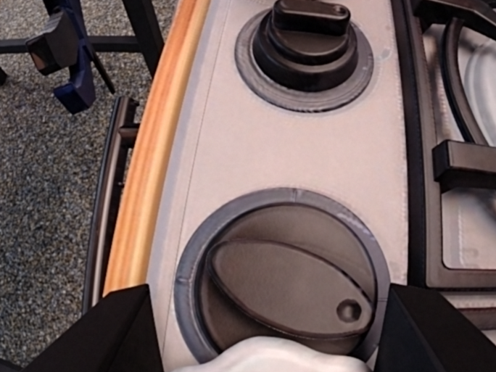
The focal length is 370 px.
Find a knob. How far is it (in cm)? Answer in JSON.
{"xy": [324, 39], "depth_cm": 10.8}
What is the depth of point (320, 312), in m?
0.072
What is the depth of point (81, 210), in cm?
65.1
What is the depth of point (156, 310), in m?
0.091
